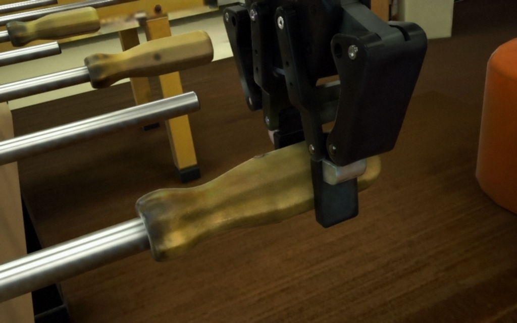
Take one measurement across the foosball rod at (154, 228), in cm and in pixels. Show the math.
True size ≈ 3.2 cm
Endpoints: (143, 195), (166, 261)
Size in pixels = √((166 - 143)² + (261 - 195)²) = 70 px
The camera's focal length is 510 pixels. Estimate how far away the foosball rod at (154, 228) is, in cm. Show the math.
Distance from the camera = focal length · true size / size in pixels = 510 · 3.2 / 70 = 23.3 cm
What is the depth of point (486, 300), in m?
1.252
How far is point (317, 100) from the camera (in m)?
0.220
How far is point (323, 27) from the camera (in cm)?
19.6
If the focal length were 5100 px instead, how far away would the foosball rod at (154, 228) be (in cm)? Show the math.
Distance from the camera = focal length · true size / size in pixels = 5100 · 3.2 / 70 = 233.1 cm
